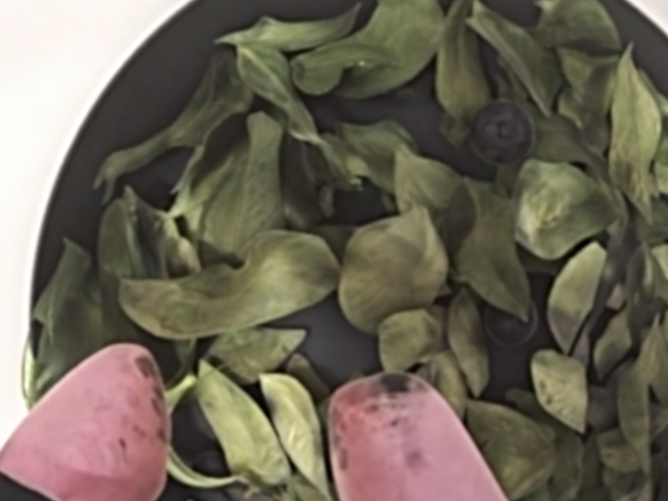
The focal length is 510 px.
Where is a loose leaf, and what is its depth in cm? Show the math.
Location: (222, 295)
Endpoints: (134, 319), (332, 255)
Size in the image = sqrt((332 - 134)**2 + (319 - 255)**2) = 208 px
Physical size ~ 4.8 cm
Depth = focal length * physical size / size in the image = 510 * 4.8 / 208 = 11.8 cm
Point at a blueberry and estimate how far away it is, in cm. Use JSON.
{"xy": [504, 124], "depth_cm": 11.6}
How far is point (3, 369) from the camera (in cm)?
13.8
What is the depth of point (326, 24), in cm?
12.7
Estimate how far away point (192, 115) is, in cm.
12.6
